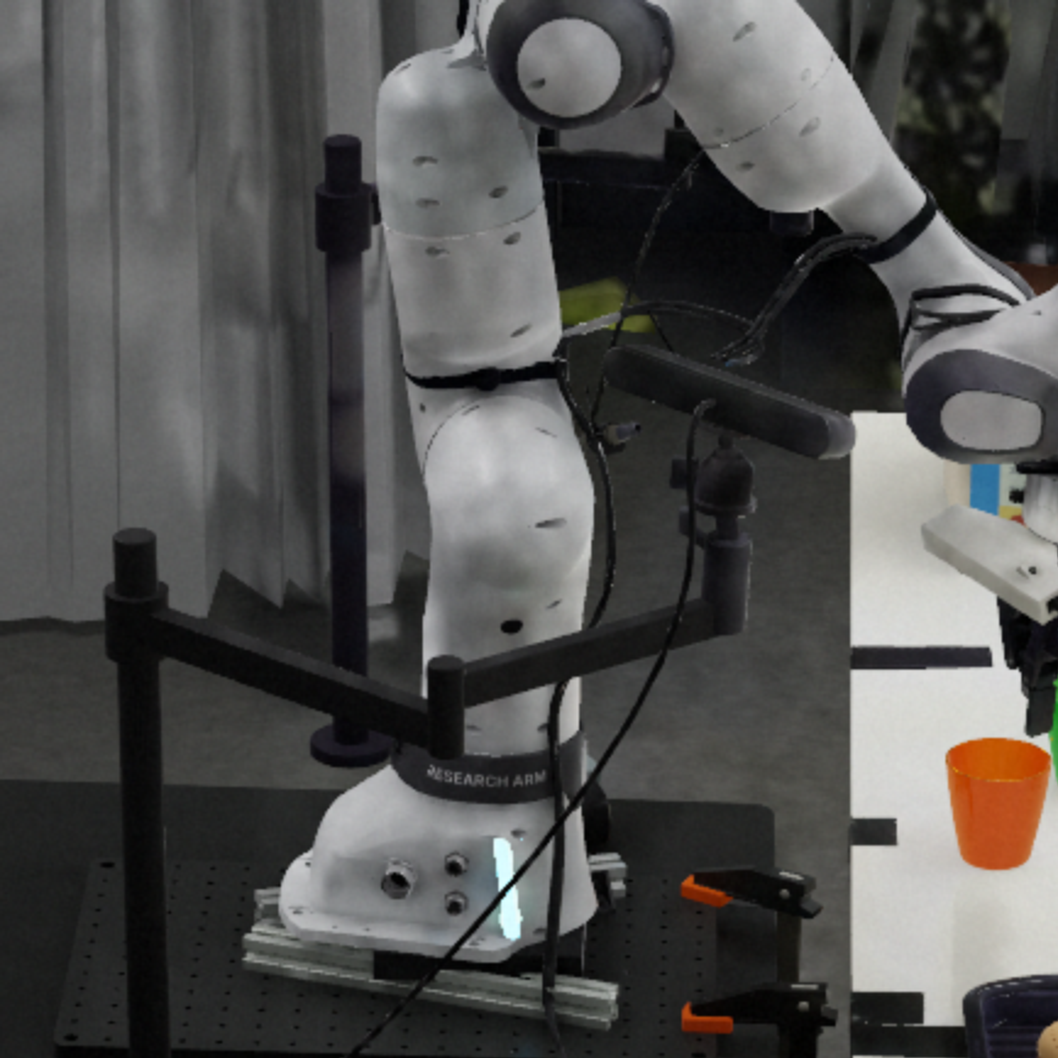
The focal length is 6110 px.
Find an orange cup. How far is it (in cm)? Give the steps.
Location: (988, 802)
Edges: (999, 737), (999, 869)
Size in pixels = 869 - 737 = 132 px
Real size ≈ 10.1 cm
Depth = focal length · real size / size in pixels = 6110 · 10.1 / 132 = 467.5 cm
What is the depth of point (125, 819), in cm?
398.7
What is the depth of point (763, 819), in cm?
462.0
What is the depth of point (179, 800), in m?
4.600
